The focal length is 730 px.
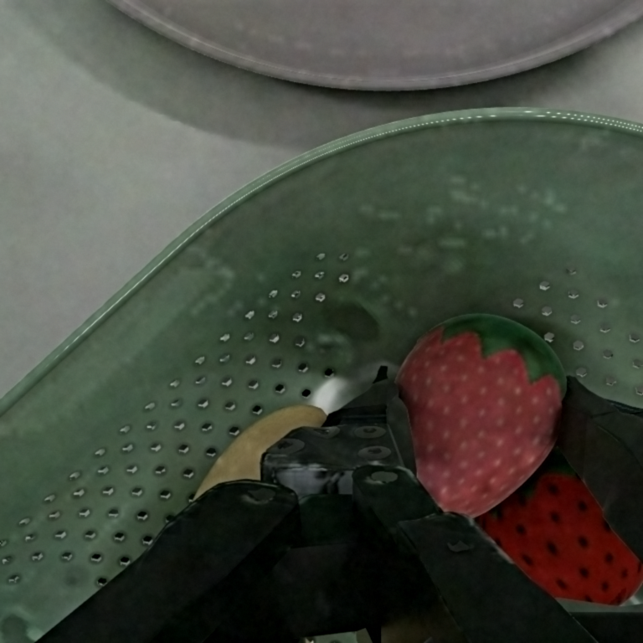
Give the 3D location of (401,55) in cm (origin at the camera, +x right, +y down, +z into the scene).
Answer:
(2.4, -8.1, 22.0)

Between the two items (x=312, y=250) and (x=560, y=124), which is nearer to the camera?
(x=560, y=124)

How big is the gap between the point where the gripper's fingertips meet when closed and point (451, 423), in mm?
24

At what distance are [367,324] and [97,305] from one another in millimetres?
83

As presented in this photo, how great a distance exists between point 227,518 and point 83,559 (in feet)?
0.432

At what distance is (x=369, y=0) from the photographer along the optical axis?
220 millimetres

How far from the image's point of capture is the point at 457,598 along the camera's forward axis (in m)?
0.071

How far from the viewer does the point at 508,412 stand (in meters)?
0.171

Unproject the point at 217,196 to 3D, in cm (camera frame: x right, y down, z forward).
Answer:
(-3.2, -3.8, 22.3)

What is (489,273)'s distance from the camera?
0.663 ft

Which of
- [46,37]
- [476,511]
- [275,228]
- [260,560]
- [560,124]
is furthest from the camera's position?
[46,37]

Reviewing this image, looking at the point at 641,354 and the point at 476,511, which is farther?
the point at 641,354

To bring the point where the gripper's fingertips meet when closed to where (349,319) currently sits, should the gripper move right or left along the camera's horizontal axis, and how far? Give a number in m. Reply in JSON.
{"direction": "left", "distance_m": 0.032}

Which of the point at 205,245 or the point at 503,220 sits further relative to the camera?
the point at 503,220

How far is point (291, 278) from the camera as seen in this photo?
19.5 centimetres

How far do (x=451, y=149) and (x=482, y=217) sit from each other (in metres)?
0.047

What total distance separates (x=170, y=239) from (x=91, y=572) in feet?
0.334

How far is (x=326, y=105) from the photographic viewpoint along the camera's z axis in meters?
0.223

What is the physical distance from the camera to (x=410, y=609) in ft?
0.294

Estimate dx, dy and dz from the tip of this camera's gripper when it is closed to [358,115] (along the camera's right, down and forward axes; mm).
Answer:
(-29, -84, 29)

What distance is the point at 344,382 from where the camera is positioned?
217 millimetres

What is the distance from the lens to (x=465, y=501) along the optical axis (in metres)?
0.174

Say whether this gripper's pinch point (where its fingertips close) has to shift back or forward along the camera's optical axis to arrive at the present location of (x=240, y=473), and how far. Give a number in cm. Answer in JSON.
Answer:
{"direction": "back", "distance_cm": 2.0}

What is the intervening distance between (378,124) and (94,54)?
0.090m

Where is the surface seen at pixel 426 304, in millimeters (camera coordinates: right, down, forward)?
(30, -5, 210)

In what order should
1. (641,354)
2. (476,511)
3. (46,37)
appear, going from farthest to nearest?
(46,37), (641,354), (476,511)

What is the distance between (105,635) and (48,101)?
7.40 inches
